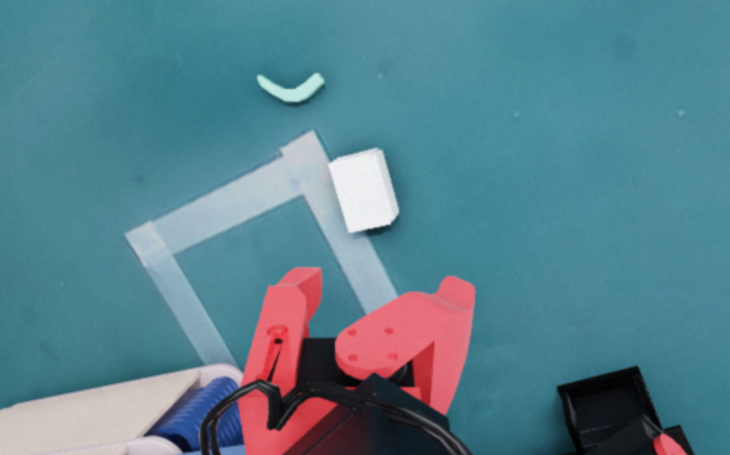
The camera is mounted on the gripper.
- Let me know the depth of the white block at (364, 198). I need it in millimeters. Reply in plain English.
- From the lens, the white block at (364, 198) is about 237 mm away.
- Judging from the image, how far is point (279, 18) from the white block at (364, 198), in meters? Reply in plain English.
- Taking depth into account, point (279, 18) and the white block at (364, 198) are 0.086 m apart.
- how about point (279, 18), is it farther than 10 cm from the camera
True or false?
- True.
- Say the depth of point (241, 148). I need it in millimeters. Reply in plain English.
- From the lens, point (241, 148) is about 261 mm away.
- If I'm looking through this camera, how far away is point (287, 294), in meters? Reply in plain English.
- Relative to the camera, point (287, 294) sits at a depth of 0.144 m.
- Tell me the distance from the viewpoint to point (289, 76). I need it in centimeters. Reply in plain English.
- The camera sees point (289, 76) at a depth of 24.5 cm.
